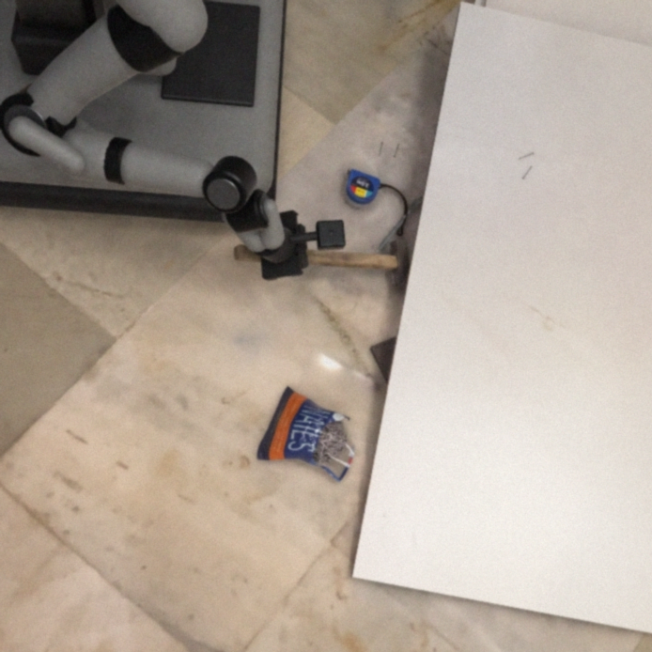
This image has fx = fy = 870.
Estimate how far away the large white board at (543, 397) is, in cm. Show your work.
Actual size ~ 105.5 cm
Edge pixels: (504, 605), (611, 37)
Size in the image = sqrt((611 - 504)**2 + (605 - 37)**2) = 578 px
Depth = focal length * actual size / size in the image = 870 * 105.5 / 578 = 158.8 cm
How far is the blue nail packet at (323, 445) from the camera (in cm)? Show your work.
Actual size ~ 15.1 cm
Edge pixels: (270, 421), (352, 459)
Size in the image = sqrt((352 - 270)**2 + (459 - 421)**2) = 90 px
Depth = focal length * actual size / size in the image = 870 * 15.1 / 90 = 146.0 cm
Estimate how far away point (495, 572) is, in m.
1.407
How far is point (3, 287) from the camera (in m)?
1.482
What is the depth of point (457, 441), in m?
1.447
